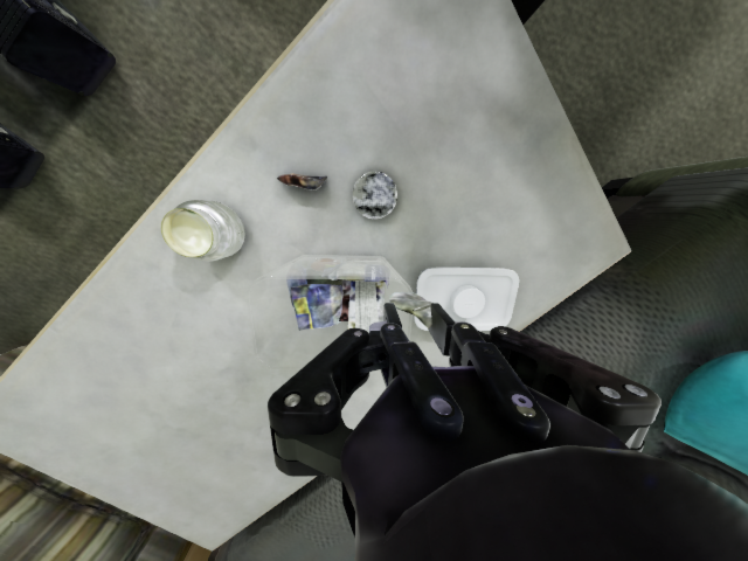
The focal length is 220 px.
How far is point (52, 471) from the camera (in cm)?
44.1
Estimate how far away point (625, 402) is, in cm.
7.3
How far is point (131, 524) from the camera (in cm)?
67.6
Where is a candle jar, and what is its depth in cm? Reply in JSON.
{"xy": [200, 219], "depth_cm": 27.9}
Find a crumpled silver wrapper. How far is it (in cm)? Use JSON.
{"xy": [399, 299], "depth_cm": 17.2}
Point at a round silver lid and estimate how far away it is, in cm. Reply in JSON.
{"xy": [382, 195], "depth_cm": 31.6}
